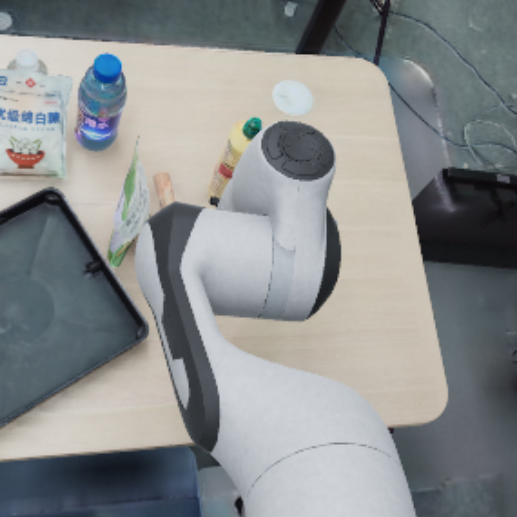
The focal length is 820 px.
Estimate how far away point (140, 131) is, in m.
1.377
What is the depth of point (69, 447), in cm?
114.2
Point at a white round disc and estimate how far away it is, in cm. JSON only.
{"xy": [289, 100], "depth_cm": 148.6}
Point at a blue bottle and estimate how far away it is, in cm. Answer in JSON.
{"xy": [89, 124], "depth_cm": 125.9}
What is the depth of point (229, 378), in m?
0.577
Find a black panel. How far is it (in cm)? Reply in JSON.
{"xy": [503, 209], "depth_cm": 209.0}
